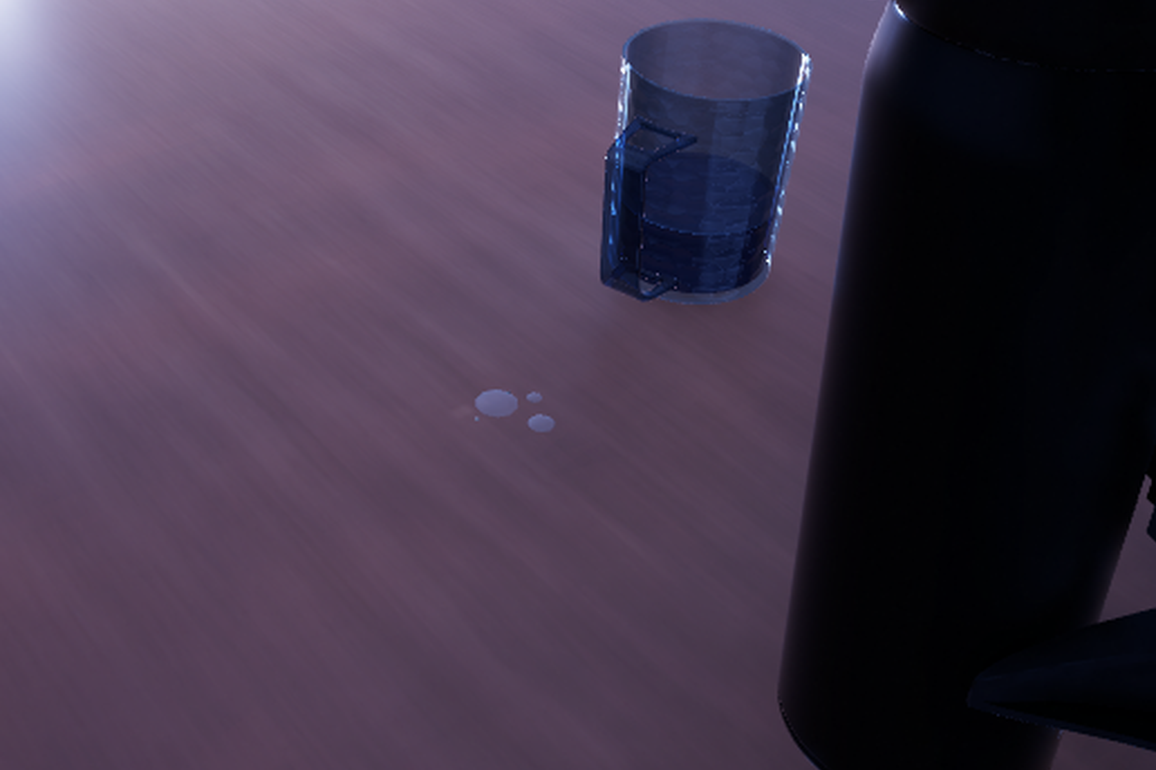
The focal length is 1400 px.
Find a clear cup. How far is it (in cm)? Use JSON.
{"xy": [724, 104], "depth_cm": 53.6}
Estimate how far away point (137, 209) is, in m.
0.651
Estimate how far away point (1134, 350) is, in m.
0.247
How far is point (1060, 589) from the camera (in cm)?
28.0
